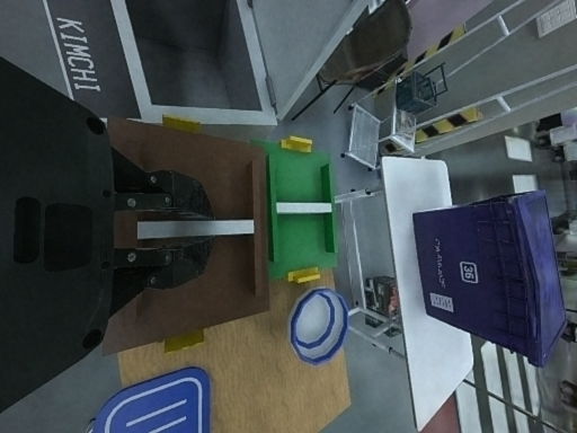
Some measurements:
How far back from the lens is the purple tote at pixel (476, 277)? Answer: 681 millimeters.
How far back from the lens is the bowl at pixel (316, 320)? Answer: 350 millimeters.
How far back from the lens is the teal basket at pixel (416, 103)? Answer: 1366 millimeters.
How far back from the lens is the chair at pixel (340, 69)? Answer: 1241 millimeters.
